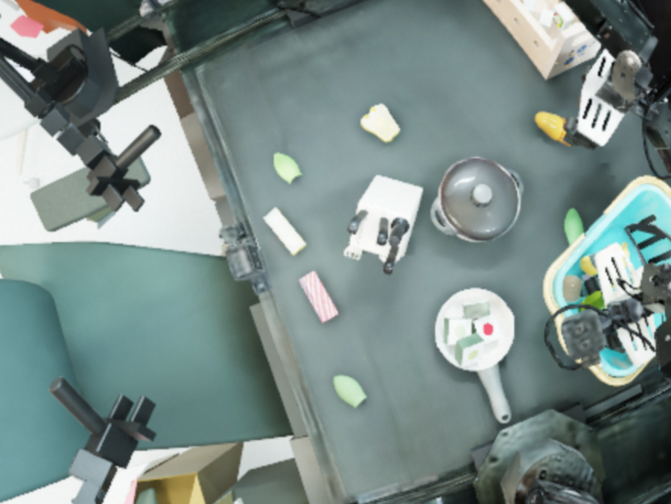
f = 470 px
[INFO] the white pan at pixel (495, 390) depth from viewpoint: 64.6 cm.
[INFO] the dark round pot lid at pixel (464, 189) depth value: 65.6 cm.
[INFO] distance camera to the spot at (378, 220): 60.5 cm.
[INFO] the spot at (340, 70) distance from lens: 78.0 cm.
